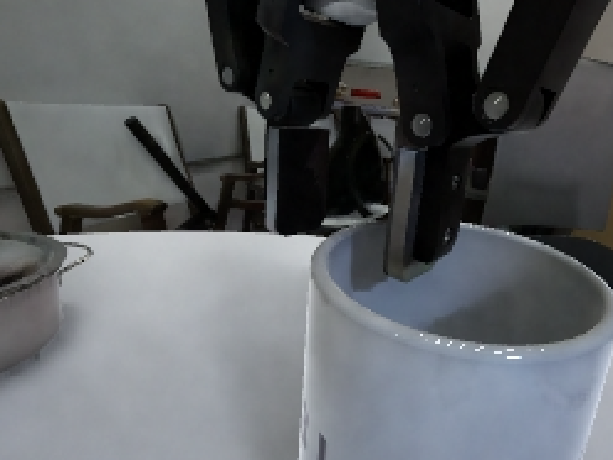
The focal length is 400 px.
### Which is farther from the spot the photo was taken from, the spot at pixel (579,300) or the spot at pixel (490,320)?
spot at pixel (490,320)

### Work out how far the spot at pixel (228,436) is from the camera's viewpoint. Give it in cm.
18.3

### camera to the spot at pixel (381,191) longer than camera to the spot at pixel (312,97)? Reply YES or NO.
YES

### Distance of the spot at pixel (418,443) from the lens in cm?
7.8

